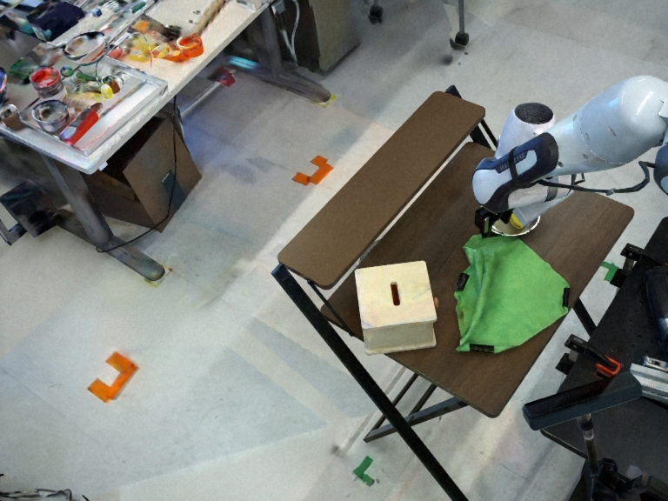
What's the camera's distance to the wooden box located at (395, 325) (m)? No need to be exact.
1.5 m.

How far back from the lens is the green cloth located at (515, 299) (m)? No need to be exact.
1.6 m.

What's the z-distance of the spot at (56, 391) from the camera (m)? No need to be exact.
2.4 m.

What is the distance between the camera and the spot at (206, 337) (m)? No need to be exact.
2.5 m.

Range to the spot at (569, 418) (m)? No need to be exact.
1.1 m.

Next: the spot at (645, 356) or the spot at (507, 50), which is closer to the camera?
The spot at (645, 356).

